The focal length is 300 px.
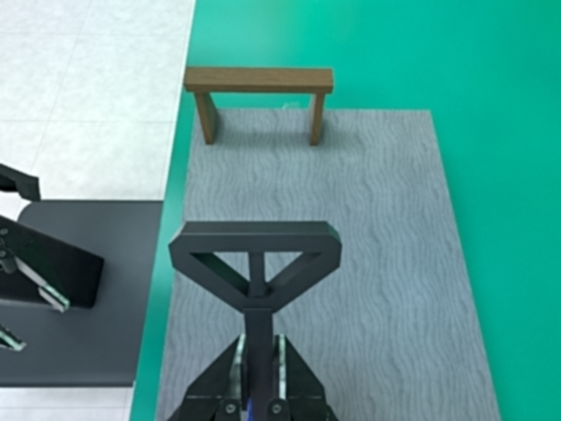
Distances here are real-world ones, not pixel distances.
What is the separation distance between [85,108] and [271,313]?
1772 mm

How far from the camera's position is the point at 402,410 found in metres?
0.269

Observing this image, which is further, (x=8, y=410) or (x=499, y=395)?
(x=8, y=410)

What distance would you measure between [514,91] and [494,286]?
0.351 m

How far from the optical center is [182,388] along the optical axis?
0.273 m

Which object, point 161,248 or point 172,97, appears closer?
point 161,248

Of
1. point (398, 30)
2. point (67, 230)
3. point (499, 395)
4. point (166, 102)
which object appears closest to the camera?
point (499, 395)

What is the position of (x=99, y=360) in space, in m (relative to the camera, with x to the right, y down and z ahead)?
(-0.513, 0.426, 0.843)

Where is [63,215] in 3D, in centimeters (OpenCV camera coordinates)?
(-73.0, 1.8, 100.1)

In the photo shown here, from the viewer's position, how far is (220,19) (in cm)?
57.0

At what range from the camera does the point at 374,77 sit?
0.521m

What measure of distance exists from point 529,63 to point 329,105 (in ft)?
1.255

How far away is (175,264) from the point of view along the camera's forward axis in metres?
0.112

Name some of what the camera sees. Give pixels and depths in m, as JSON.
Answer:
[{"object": "handle", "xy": [318, 235], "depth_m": 0.107}]

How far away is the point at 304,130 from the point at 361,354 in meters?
0.262

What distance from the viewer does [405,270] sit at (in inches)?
12.44

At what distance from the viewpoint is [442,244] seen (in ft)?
1.074

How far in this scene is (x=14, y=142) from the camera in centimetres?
141.1
